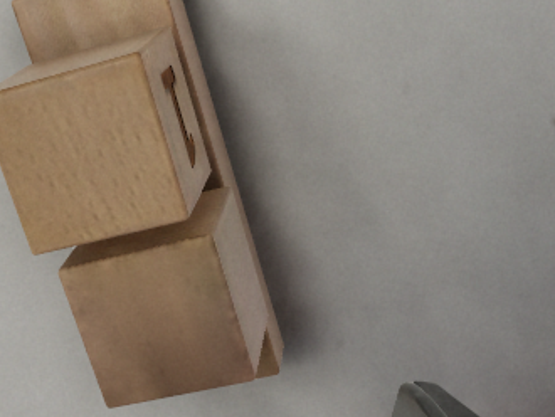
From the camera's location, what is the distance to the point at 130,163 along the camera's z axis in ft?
0.578

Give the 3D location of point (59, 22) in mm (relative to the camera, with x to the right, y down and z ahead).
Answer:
(-42, -36, 200)

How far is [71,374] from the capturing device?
0.242m

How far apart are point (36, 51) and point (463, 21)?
84mm

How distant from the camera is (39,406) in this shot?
0.245 metres

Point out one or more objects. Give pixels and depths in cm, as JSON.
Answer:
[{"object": "light wooden cube", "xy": [96, 142], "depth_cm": 17.5}]

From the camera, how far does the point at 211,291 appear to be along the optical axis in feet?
0.598

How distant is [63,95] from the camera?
17.3 centimetres

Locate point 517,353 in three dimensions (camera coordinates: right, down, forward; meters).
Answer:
(0.053, 0.033, 0.231)

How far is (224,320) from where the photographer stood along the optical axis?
0.603ft

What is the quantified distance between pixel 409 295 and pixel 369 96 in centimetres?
4.5

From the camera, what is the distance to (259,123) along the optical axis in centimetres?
21.9

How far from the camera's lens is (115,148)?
0.175m

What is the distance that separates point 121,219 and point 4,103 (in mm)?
28
